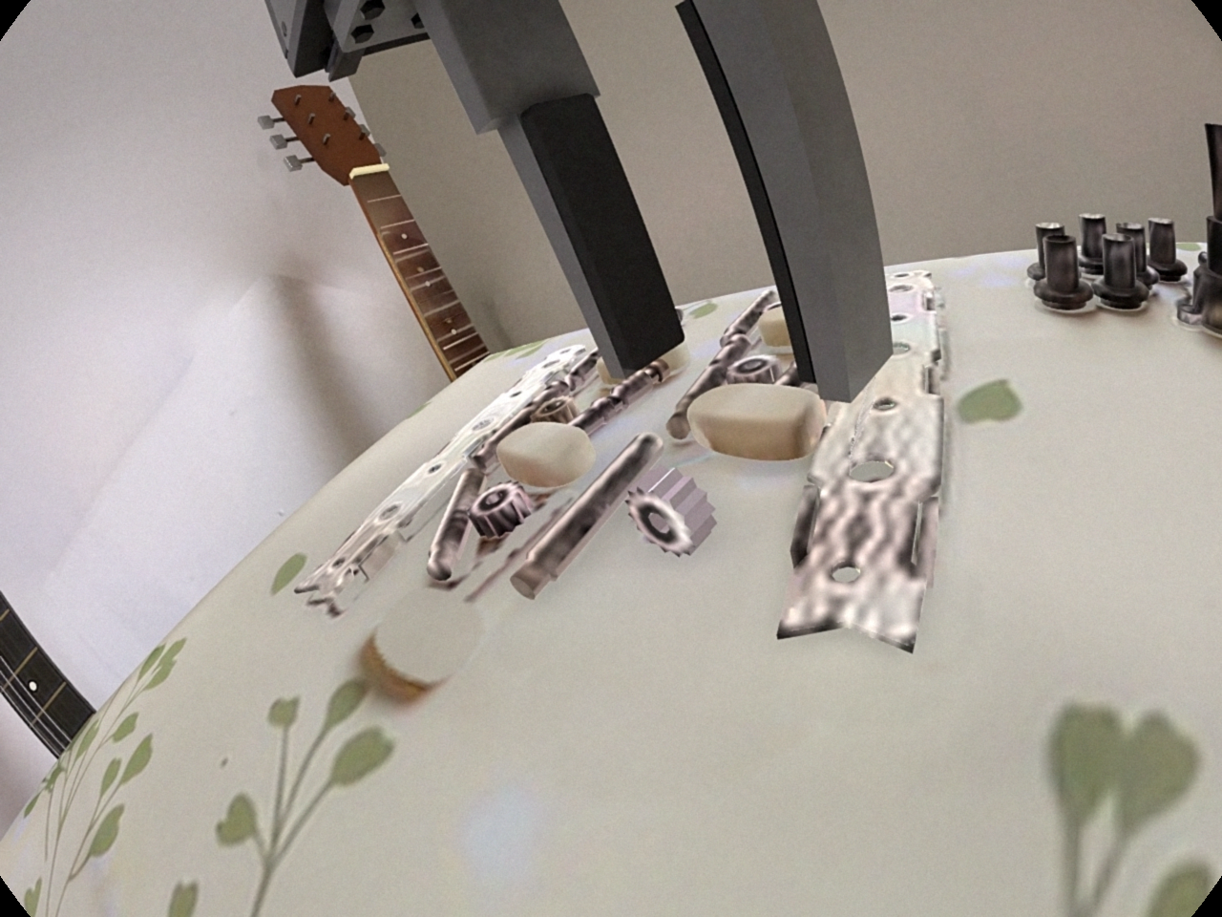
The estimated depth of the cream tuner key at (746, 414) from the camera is 2.8 inches.
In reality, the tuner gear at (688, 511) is 0.4 inches wide.
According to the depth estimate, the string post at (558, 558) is 2.5 inches from the camera.
